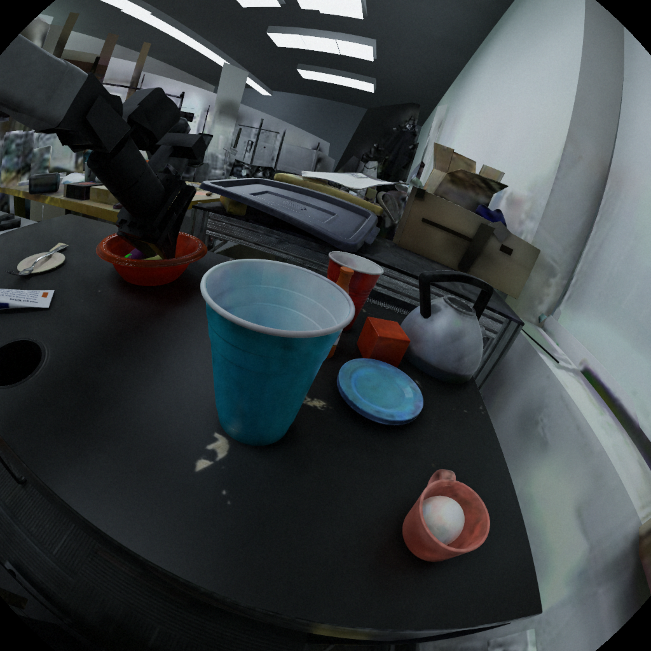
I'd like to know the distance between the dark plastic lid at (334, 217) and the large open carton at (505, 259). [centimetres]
48.9 cm

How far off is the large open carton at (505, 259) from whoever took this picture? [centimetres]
69.0 cm

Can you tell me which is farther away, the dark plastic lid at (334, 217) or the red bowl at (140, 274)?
the dark plastic lid

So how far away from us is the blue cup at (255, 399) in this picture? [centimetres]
17.4 cm

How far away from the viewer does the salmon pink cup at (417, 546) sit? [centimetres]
14.6 cm

